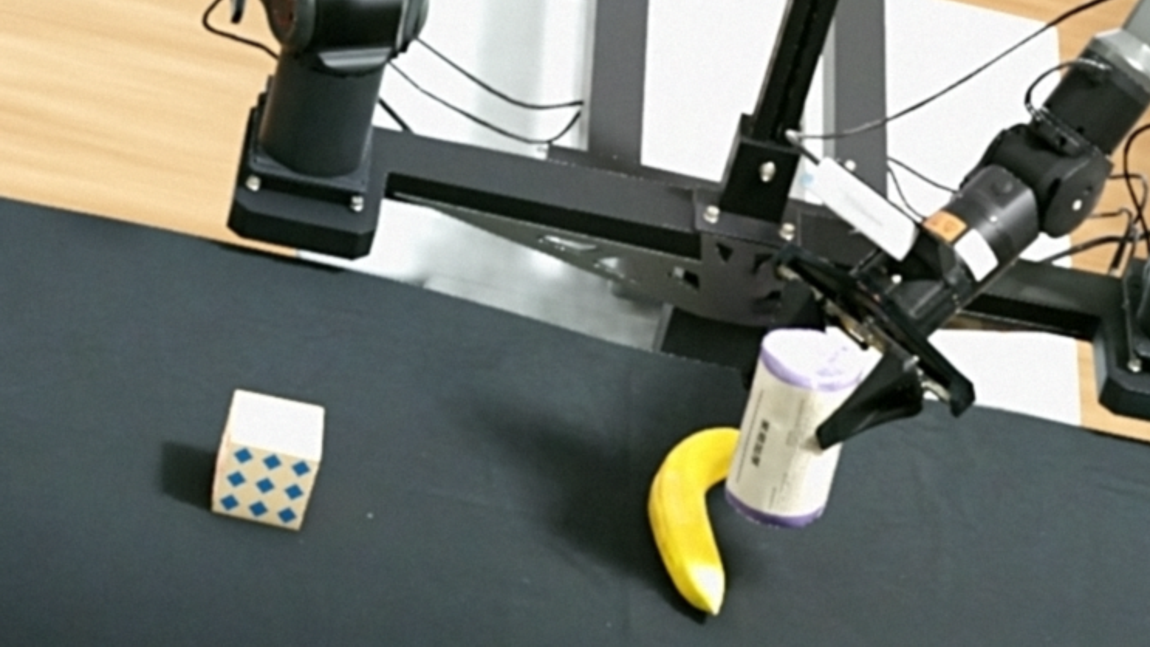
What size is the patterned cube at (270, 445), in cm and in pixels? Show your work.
Actual span: about 7.7 cm
Edge pixels: (254, 519), (281, 401)
Span in the image = sqrt((281 - 254)^2 + (519 - 401)^2) = 121 px
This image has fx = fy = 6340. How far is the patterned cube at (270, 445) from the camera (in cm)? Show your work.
Depth = focal length * actual span / span in the image = 6340 * 7.7 / 121 = 403.5 cm
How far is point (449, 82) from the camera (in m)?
4.701
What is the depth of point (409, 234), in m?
4.513
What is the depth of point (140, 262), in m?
4.188
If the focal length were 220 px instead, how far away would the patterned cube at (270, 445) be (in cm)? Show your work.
Depth = focal length * actual span / span in the image = 220 * 7.7 / 121 = 14.0 cm
